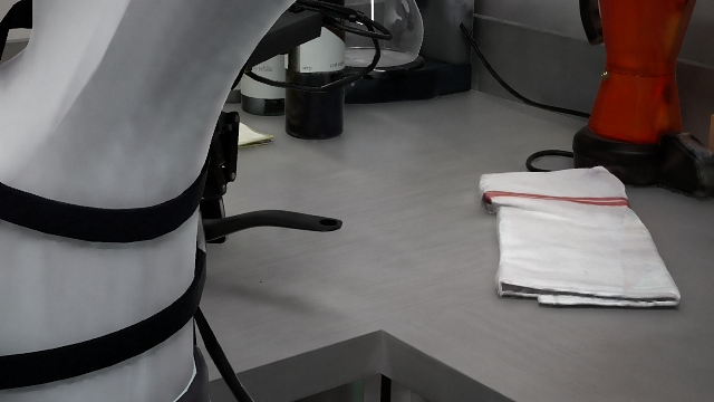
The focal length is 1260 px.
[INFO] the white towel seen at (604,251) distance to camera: 3.8 ft
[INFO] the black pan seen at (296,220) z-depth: 3.2 ft
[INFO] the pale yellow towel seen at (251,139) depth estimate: 5.0 ft
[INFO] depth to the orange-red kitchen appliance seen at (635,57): 4.5 ft
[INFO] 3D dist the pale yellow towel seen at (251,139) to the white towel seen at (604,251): 1.7 ft
